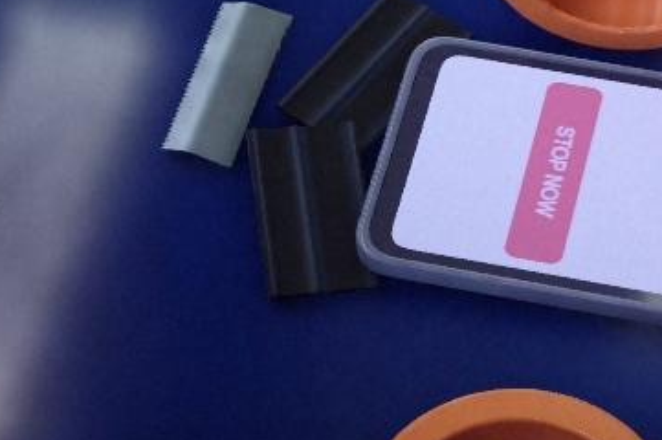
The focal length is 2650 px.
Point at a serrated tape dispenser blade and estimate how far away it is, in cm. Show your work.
Location: (208, 92)
Edge pixels: (194, 72), (258, 98)
Apparent size = √((258 − 194)² + (98 − 72)²) = 69 px
Physical size ≈ 2.0 cm
Depth = focal length × physical size / apparent size = 2650 × 2.0 / 69 = 76.8 cm
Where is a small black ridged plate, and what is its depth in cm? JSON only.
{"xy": [318, 164], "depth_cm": 72.8}
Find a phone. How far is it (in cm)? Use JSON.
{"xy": [567, 220], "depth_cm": 71.1}
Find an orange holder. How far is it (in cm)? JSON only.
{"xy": [580, 437], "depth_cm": 64.2}
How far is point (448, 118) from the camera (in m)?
0.732
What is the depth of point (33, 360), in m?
0.696
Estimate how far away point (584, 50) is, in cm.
75.9
